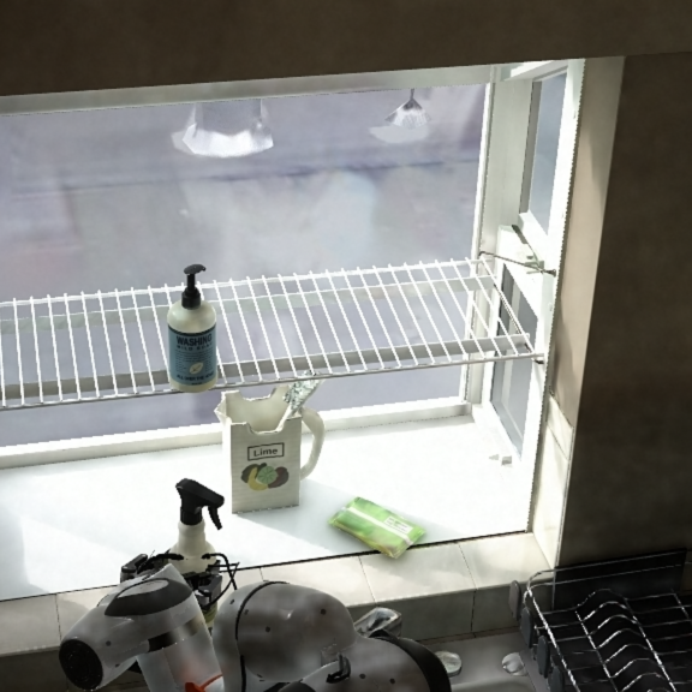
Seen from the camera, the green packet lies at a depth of 8.3 ft.
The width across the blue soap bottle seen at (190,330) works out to 0.2 ft.
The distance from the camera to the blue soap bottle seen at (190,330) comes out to 7.2 ft.
